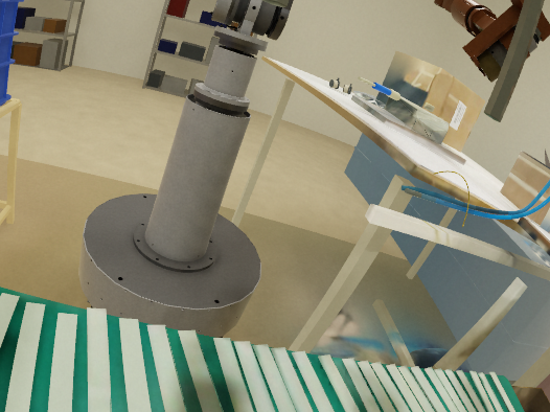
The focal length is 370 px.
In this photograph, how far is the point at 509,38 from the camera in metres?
0.446

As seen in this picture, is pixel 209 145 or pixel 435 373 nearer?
pixel 435 373

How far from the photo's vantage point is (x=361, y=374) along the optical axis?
27.6 cm

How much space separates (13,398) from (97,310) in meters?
0.089

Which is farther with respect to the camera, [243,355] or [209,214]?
[209,214]

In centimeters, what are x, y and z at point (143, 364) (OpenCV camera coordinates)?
(-7.9, 9.7, 20.4)

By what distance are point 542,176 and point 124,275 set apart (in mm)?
1146

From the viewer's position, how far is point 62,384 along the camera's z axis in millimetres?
165

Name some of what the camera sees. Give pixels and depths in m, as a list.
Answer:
- white strip [17, 389]: 0.148 m

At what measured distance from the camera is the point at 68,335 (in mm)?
196

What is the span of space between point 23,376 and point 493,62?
65.1cm

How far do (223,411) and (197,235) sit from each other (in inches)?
30.27

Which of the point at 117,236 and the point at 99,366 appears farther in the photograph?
the point at 117,236

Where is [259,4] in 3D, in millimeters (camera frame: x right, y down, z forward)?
(-13, -430, 724)

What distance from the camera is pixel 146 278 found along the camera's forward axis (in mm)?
866

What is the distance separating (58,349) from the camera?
18.3 cm

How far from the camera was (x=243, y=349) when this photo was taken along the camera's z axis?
251mm

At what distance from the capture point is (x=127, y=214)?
106.8cm
